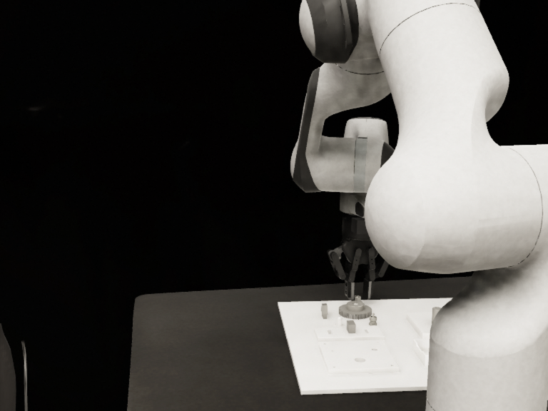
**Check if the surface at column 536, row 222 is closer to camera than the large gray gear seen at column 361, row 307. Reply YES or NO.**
YES

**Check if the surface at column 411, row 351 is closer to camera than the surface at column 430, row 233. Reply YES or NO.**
NO

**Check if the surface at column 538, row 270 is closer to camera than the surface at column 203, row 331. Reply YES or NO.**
YES

